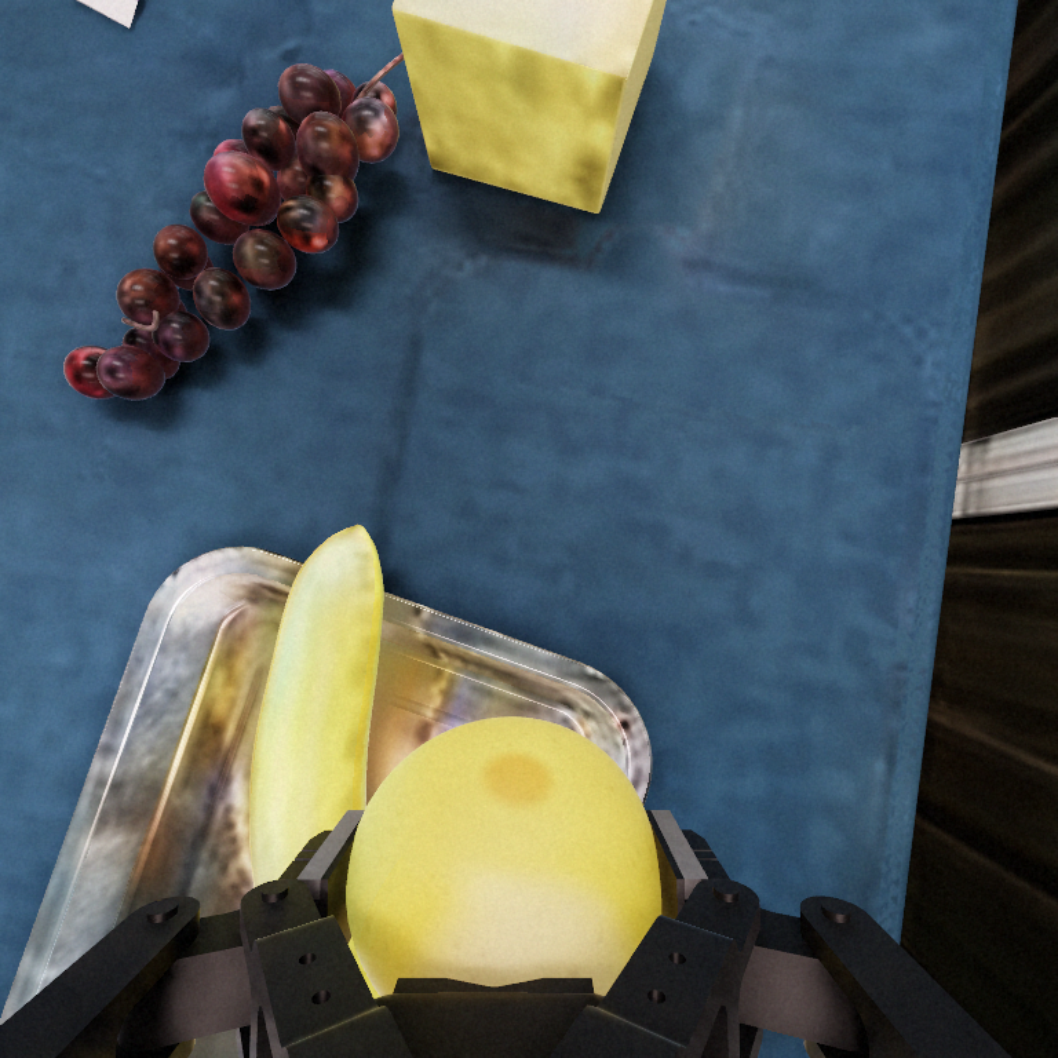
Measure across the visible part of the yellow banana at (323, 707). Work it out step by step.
Physical span ≈ 3.5 cm
Endpoints: (261, 702), (371, 711)
Span in pixels = sqrt((371 - 261)^2 + (711 - 702)^2) = 110 px
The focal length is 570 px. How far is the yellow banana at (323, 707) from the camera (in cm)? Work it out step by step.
Depth = focal length * physical span / span in pixels = 570 * 3.5 / 110 = 18.1 cm
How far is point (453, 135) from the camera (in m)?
0.206
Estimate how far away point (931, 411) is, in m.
0.223
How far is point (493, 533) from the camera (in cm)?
22.1
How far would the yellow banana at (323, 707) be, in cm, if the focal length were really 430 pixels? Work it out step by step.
Depth = focal length * physical span / span in pixels = 430 * 3.5 / 110 = 13.7 cm
